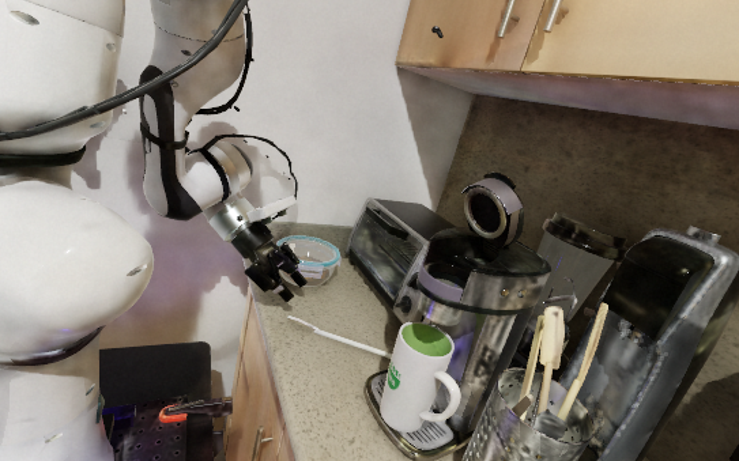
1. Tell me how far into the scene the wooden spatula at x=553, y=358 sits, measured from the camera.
Around 18.4 in.
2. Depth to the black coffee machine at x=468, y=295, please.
I'd say 17.6 in.
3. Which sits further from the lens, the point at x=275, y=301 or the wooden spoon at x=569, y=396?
The point at x=275, y=301 is farther.
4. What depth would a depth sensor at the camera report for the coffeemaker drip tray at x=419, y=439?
21.4 in from the camera.
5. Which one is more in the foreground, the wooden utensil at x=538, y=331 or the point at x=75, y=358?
The point at x=75, y=358 is in front.
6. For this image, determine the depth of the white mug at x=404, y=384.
It's roughly 19.7 in from the lens.
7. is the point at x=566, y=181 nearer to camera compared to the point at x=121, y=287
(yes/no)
no
